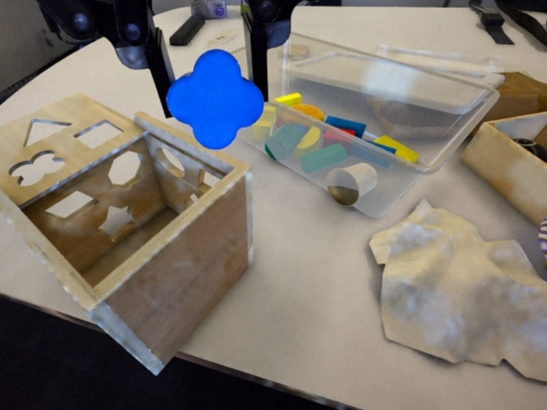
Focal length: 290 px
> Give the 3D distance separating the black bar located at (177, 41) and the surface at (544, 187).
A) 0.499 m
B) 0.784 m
B) 0.784 m
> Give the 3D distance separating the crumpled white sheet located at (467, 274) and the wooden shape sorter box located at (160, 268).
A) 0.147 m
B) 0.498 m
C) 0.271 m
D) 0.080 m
C) 0.271 m
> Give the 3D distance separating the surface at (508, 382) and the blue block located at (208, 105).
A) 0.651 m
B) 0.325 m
B) 0.325 m
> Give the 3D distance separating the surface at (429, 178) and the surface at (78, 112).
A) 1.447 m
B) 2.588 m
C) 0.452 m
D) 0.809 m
C) 0.452 m
